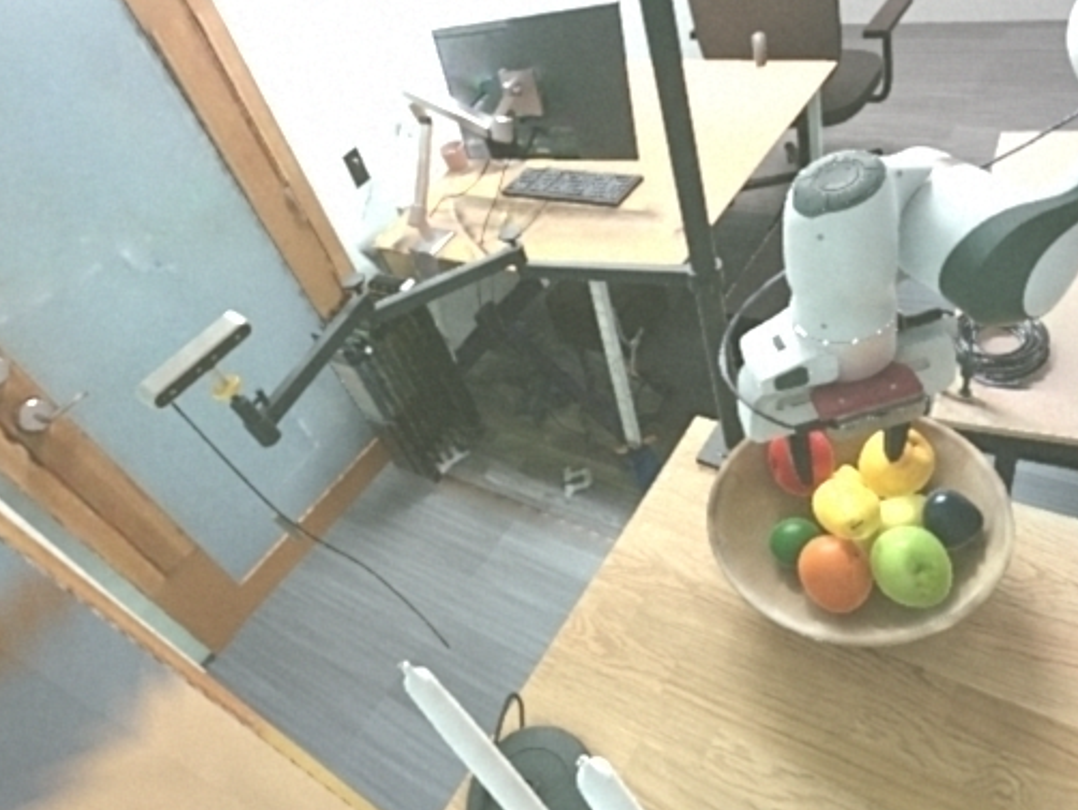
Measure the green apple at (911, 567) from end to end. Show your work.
True size ≈ 8.1 cm
Opposite edges: (911, 526), (911, 605)
Size in the image = 605 - 526 = 79 px
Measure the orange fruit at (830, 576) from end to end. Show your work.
True size ≈ 7.5 cm
Opposite edges: (811, 596), (860, 547)
Size in the image = √((860 - 811)² + (596 - 547)²) = 69 px
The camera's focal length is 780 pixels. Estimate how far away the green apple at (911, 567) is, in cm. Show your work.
Depth = focal length × true size / size in the image = 780 × 8.1 / 79 = 80.0 cm
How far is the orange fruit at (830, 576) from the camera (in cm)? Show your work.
Depth = focal length × true size / size in the image = 780 × 7.5 / 69 = 84.8 cm
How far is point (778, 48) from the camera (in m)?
2.348
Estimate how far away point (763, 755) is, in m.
0.807
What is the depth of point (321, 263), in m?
2.106
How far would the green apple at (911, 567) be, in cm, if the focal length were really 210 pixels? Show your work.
Depth = focal length × true size / size in the image = 210 × 8.1 / 79 = 21.5 cm
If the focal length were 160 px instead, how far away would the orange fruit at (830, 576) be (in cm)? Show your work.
Depth = focal length × true size / size in the image = 160 × 7.5 / 69 = 17.4 cm
